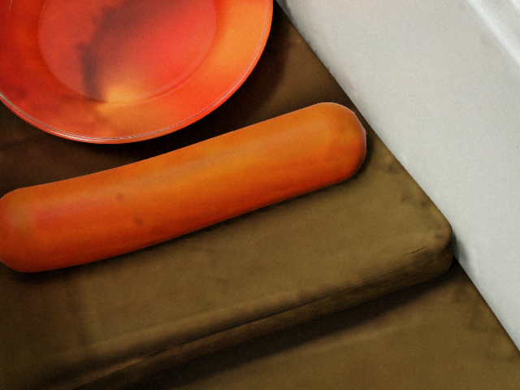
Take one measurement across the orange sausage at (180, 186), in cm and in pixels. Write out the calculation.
Real size ~ 2.5 cm
Opposite edges: (170, 151), (193, 231)
Apparent size = sqrt((193 - 170)**2 + (231 - 151)**2) = 83 px
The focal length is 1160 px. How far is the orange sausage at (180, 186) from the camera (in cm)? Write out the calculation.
Depth = focal length * real size / apparent size = 1160 * 2.5 / 83 = 34.9 cm
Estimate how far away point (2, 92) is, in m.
0.357
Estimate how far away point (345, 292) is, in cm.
33.8
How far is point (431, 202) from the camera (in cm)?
33.7
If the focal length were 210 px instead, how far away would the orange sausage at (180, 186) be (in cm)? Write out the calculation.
Depth = focal length * real size / apparent size = 210 * 2.5 / 83 = 6.3 cm
